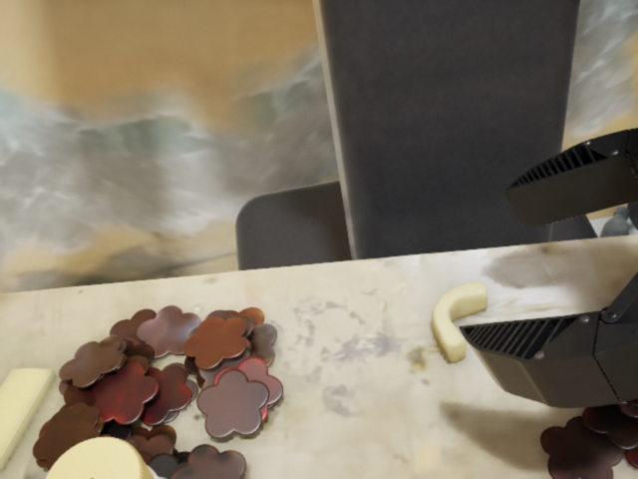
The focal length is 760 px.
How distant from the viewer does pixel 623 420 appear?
0.400 m

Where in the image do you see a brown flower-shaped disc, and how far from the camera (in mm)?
(104,357), 463 mm

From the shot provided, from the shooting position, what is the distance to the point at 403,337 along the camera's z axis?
46.2 cm

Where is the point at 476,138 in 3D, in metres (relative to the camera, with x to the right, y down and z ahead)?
(0.118, -0.076, 0.574)

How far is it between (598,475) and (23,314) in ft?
1.221

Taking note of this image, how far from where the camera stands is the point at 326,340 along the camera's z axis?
18.43 inches

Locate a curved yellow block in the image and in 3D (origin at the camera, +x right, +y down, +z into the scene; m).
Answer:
[455,346], at (0.077, 0.061, 0.431)

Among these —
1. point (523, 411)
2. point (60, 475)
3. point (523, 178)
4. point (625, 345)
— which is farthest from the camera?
point (523, 411)

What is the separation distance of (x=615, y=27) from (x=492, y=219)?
1.861 feet

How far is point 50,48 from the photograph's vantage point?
0.987 m

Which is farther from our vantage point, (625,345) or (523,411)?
(523,411)

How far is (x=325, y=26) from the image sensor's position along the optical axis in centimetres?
51.4

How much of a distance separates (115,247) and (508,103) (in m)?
0.833

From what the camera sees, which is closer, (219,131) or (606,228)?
(219,131)

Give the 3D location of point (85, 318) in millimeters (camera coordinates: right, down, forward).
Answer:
(-155, 53, 506)

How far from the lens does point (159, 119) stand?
1078 mm

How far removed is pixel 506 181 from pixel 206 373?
0.977 feet

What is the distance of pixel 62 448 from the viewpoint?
0.423m

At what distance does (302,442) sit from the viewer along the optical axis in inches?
16.62

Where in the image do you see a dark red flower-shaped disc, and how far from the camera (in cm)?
(116, 394), 44.6 cm
